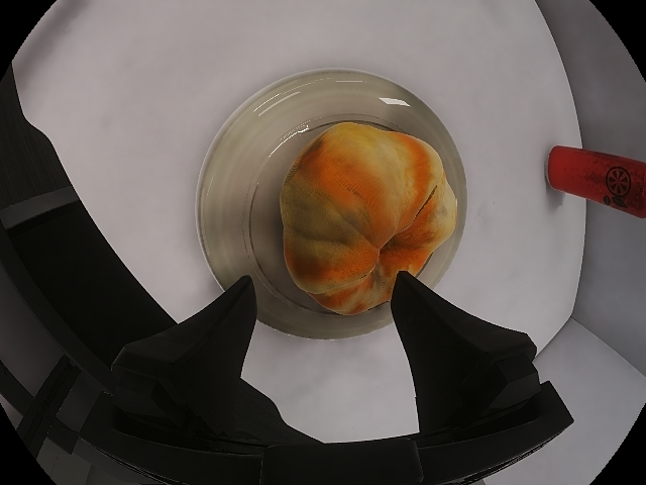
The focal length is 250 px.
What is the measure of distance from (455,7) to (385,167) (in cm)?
21.4

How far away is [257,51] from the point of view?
12.9cm

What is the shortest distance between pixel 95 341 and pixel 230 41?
0.396 metres

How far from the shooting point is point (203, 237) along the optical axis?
0.455ft

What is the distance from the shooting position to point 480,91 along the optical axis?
6.47 inches

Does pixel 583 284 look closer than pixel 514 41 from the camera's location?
No

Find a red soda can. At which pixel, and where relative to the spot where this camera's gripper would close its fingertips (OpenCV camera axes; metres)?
(575,167), offset (0.274, -0.105, 0.043)

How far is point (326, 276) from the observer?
0.110m

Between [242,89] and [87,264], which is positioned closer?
[242,89]

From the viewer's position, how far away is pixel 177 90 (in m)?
0.127

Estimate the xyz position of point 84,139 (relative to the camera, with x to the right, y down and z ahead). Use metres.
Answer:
(-0.188, -0.081, 0.118)

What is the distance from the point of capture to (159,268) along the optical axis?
0.167 metres

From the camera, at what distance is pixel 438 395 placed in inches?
2.50

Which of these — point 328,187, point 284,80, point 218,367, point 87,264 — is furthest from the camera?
point 87,264

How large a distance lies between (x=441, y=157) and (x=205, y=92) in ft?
0.537

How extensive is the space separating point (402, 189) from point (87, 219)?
52.2 centimetres

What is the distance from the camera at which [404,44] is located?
0.467ft

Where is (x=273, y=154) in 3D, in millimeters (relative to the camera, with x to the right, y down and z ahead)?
(-26, -47, 124)
